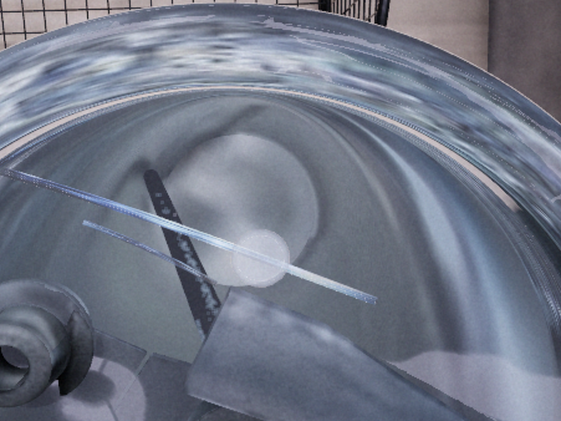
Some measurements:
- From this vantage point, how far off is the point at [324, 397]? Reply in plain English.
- The depth of the point at [324, 397] is 5.9 cm.
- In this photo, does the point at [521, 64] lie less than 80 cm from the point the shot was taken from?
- Yes
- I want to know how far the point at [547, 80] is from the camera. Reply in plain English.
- The depth of the point at [547, 80] is 29.3 cm.
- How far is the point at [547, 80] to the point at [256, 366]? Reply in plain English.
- The distance from the point at [547, 80] to the point at [256, 366] is 27.7 cm.
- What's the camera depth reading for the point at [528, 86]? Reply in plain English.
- Along the camera's viewing axis, the point at [528, 86] is 31.9 cm out.
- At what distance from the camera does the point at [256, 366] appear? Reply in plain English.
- The range from the camera to the point at [256, 366] is 5.9 cm.
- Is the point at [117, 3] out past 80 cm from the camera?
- No
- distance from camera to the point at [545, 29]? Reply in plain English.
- Looking through the camera, the point at [545, 29] is about 29.5 cm away.
